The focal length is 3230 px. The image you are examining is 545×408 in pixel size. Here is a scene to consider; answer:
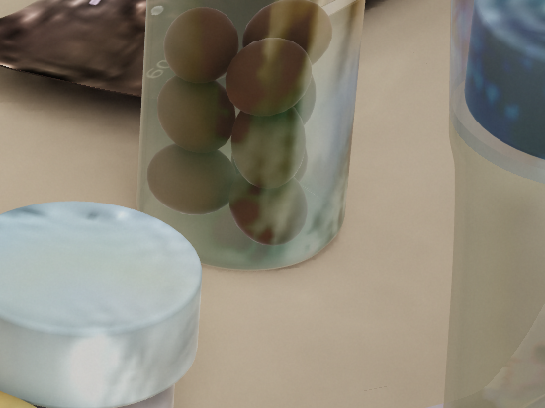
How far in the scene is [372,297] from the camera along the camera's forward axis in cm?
77.7

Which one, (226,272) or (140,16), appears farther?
(140,16)

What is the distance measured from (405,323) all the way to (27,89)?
141 millimetres

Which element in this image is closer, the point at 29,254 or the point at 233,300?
the point at 29,254

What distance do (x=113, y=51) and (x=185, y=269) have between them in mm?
176

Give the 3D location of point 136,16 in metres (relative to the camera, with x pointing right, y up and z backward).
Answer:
(-0.036, 0.049, -0.846)

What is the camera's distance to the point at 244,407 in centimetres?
73.3

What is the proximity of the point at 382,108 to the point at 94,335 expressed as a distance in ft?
0.727

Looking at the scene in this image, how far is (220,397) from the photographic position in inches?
28.98

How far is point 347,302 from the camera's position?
0.774 m

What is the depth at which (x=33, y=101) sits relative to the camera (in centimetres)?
84.8

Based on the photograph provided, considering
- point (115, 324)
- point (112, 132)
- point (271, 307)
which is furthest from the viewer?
point (112, 132)

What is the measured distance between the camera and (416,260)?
0.793m

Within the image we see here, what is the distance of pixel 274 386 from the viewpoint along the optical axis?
741 mm

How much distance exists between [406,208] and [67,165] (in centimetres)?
8.7

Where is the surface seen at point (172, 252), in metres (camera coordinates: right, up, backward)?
(-0.021, -0.010, -0.679)

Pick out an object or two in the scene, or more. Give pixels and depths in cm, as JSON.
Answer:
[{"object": "clear jar", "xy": [249, 114], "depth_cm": 75.8}]

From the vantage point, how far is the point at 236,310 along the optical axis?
76.8 centimetres
